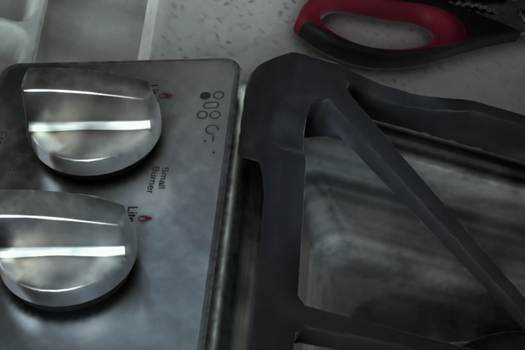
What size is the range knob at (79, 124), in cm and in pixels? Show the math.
Actual size: about 5.5 cm
Opposite edges: (25, 124), (161, 124)
Size in the image = 161 - 25 = 136 px
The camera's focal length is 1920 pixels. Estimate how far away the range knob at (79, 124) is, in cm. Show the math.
Depth = focal length * actual size / size in the image = 1920 * 5.5 / 136 = 77.6 cm
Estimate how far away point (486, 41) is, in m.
0.916
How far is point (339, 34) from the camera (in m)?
0.901
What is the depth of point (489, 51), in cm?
92.5
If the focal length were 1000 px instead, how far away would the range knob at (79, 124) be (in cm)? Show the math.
Depth = focal length * actual size / size in the image = 1000 * 5.5 / 136 = 40.4 cm
